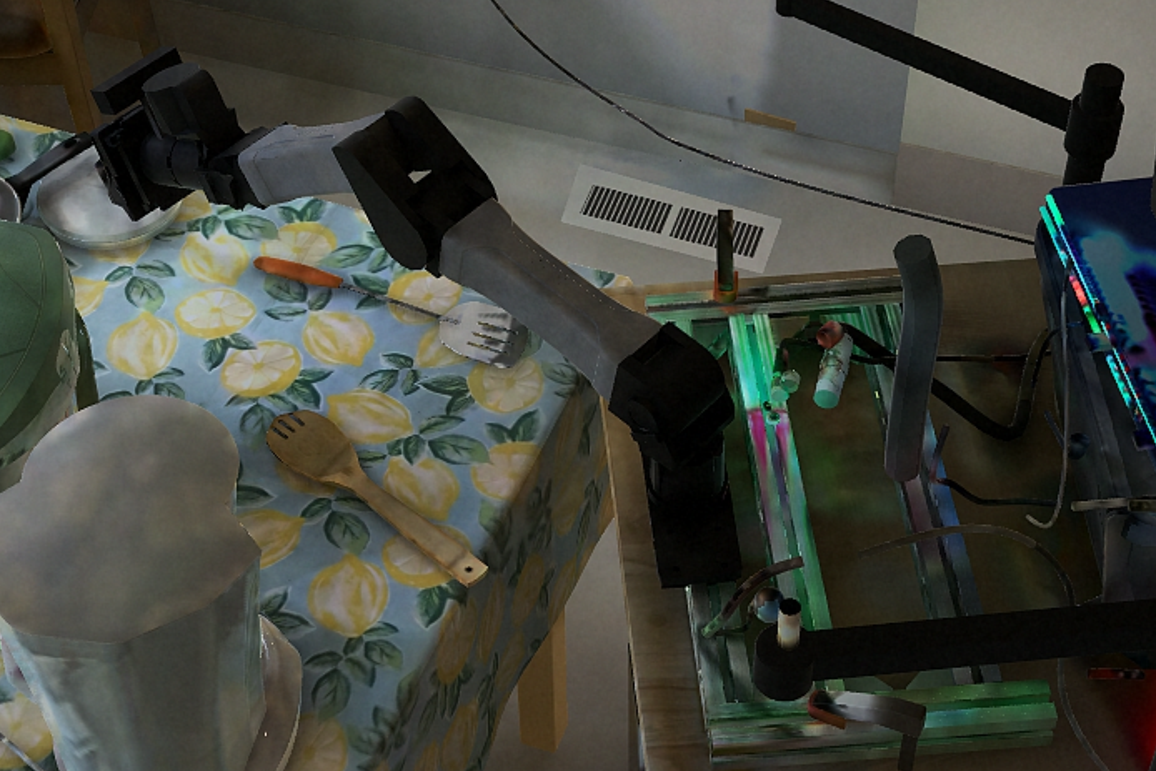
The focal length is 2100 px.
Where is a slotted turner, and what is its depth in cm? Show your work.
Position in the image: (458, 328)
Opposite edges: (258, 257), (526, 347)
Span in the image = sqrt((526 - 258)^2 + (347 - 257)^2) = 283 px
Real span: about 30.1 cm
Depth = focal length * real span / span in the image = 2100 * 30.1 / 283 = 223.4 cm
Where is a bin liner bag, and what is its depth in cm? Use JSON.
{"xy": [50, 415], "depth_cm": 178.0}
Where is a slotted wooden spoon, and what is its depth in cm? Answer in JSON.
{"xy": [320, 448], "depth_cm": 197.4}
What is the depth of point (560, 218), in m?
3.334
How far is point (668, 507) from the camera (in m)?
1.763
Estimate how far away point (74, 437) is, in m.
1.575
